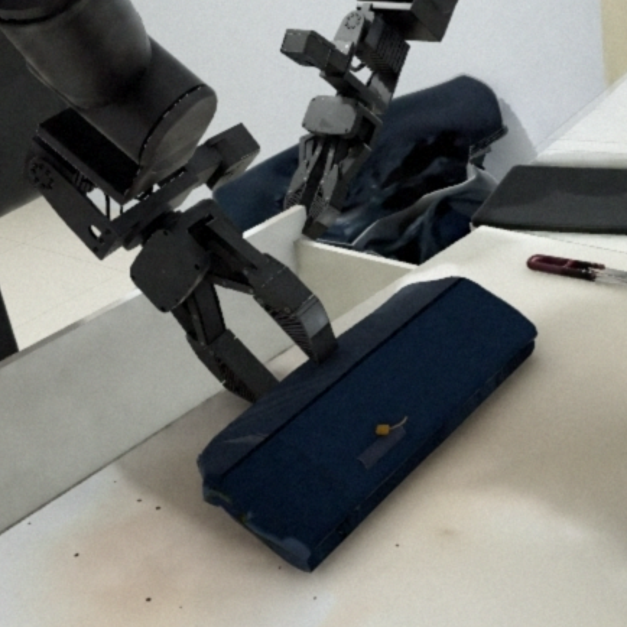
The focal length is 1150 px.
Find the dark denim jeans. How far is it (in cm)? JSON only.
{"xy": [275, 451], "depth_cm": 77.1}
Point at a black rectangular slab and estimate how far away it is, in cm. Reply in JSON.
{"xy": [595, 189], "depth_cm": 136.7}
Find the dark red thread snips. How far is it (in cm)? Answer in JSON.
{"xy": [545, 266], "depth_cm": 109.1}
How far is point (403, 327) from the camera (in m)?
0.897
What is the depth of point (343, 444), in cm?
79.3
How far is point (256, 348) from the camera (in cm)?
137.1
